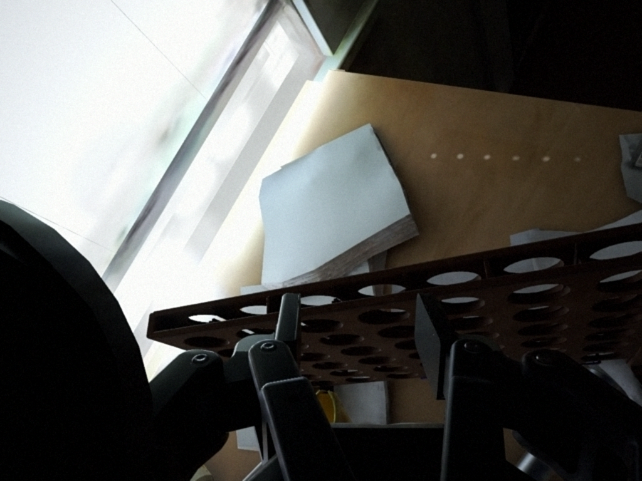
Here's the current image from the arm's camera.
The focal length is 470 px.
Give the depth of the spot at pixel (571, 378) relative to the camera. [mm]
approx. 121 millimetres
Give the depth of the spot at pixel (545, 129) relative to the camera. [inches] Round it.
approx. 19 inches
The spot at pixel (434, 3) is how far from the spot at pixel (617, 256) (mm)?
approx. 712 millimetres
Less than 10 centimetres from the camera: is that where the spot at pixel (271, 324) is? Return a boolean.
false
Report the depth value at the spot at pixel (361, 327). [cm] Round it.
approx. 24 centimetres
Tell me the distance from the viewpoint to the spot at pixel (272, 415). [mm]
approx. 103 millimetres
